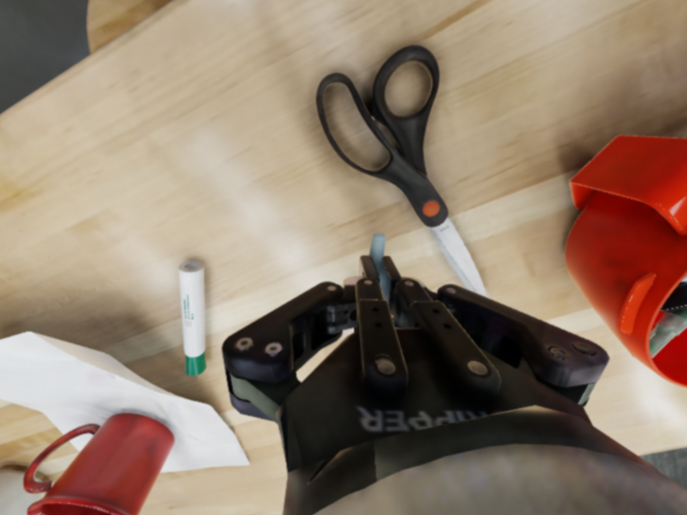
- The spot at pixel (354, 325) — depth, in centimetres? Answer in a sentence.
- As far as I can tell, the spot at pixel (354, 325) is 12.7 centimeters from the camera.
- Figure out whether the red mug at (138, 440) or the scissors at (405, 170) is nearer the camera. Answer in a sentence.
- Looking at the scissors at (405, 170) and the red mug at (138, 440), what sits nearer the lens is the scissors.
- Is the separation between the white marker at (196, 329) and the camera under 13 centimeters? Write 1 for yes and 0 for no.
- 0
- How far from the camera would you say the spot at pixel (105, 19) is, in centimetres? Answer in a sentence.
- The spot at pixel (105, 19) has a depth from the camera of 36.7 centimeters.
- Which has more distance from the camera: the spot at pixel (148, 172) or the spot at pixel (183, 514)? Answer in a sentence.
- Of the spot at pixel (183, 514) and the spot at pixel (148, 172), the camera is farther from the spot at pixel (183, 514).
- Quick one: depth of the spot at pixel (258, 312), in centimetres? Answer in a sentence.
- The range from the camera to the spot at pixel (258, 312) is 22.9 centimeters.
